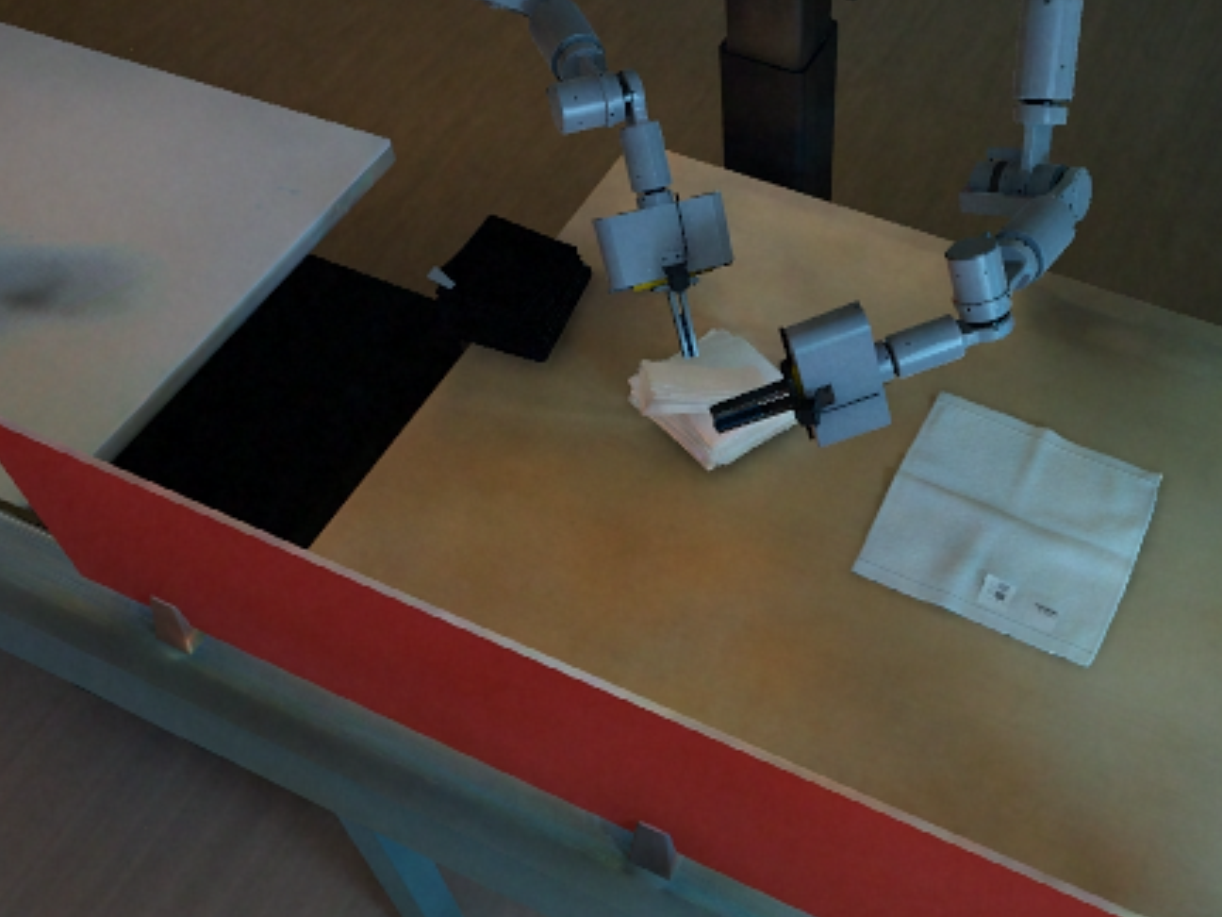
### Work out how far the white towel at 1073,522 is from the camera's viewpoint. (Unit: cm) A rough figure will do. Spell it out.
one hundred seventy-one centimetres

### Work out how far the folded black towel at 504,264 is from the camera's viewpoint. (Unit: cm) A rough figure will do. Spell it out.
one hundred eighty-four centimetres

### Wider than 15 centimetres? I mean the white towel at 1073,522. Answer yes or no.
yes

